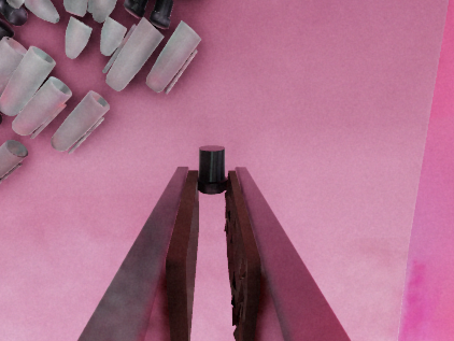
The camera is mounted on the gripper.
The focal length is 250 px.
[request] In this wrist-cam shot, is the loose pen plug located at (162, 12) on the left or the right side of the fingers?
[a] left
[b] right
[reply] [a] left
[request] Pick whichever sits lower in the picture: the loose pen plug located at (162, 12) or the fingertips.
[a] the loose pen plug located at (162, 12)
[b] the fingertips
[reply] [b] the fingertips
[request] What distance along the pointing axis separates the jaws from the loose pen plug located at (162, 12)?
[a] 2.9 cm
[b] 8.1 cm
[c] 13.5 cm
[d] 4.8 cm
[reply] [d] 4.8 cm
